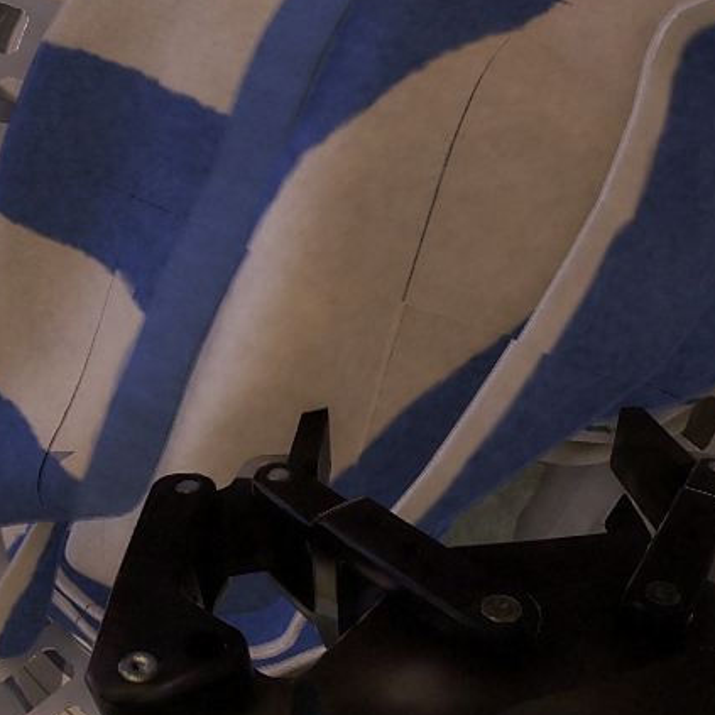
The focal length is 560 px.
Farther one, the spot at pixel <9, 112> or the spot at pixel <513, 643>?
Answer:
spot at pixel <9, 112>
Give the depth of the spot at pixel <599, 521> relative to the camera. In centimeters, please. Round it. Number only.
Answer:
27
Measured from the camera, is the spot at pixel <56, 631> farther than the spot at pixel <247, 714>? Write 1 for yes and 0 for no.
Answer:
1
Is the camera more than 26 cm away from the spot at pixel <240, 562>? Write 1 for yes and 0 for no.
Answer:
0
